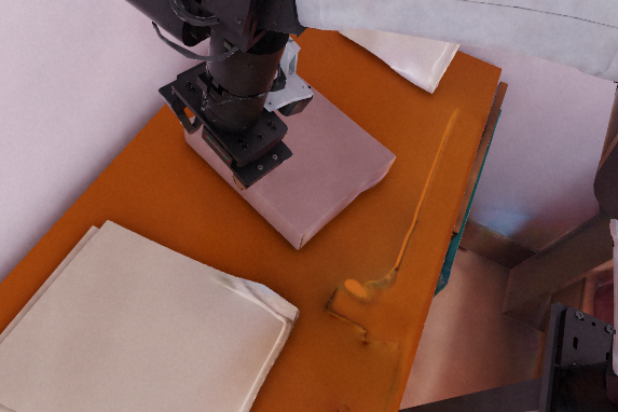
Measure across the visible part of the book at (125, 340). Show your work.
Real span ≈ 26.1 cm
Opposite edges: (40, 298), (251, 404)
Span in pixels = √((251 - 40)² + (404 - 298)²) = 236 px
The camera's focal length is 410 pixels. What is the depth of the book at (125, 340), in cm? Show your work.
Depth = focal length × real span / span in pixels = 410 × 26.1 / 236 = 45.3 cm
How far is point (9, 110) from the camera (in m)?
0.425
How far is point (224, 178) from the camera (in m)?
0.591
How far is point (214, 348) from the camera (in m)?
0.457
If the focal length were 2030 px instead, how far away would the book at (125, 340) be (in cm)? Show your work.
Depth = focal length × real span / span in pixels = 2030 × 26.1 / 236 = 224.5 cm
